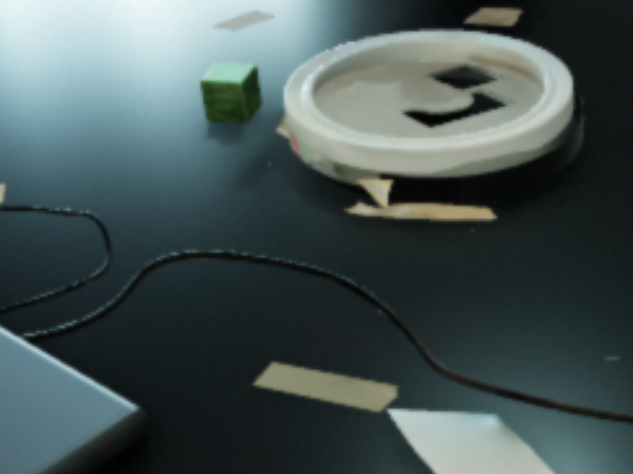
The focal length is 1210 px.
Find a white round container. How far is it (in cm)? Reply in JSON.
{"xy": [381, 97], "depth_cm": 75.6}
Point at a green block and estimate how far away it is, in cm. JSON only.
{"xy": [230, 105], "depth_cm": 77.7}
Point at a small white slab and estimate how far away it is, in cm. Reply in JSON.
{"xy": [498, 467], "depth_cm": 50.9}
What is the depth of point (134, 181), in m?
0.73
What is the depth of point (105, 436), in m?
0.52
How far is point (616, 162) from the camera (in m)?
0.73
